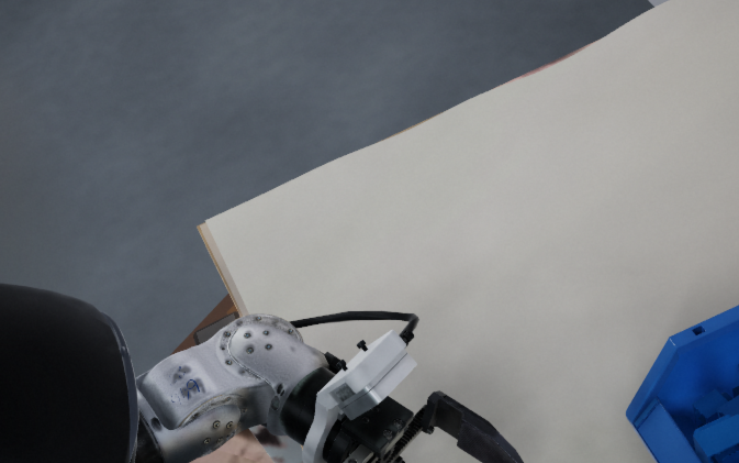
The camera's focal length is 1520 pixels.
**Question:** Which one is more distant from the lens: the point at (524, 301) or the point at (110, 239)? Return JSON.
**Answer:** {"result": "point at (110, 239)"}

**Question:** Which one is more distant from the lens: the point at (530, 278) or the point at (364, 103)? Return JSON.
**Answer:** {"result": "point at (364, 103)"}

**Question:** Which one is more distant from the lens: the point at (42, 255) or the point at (437, 415)? Return JSON.
**Answer:** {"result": "point at (42, 255)"}

**Question:** How far apart, point to point, are the point at (720, 245) and the point at (437, 415) in cm? Round it. Return JSON.
**Answer:** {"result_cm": 26}

**Question:** What distance is the point at (720, 245) from the camera at in cm? Round it. Return JSON.
**Answer:** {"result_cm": 109}

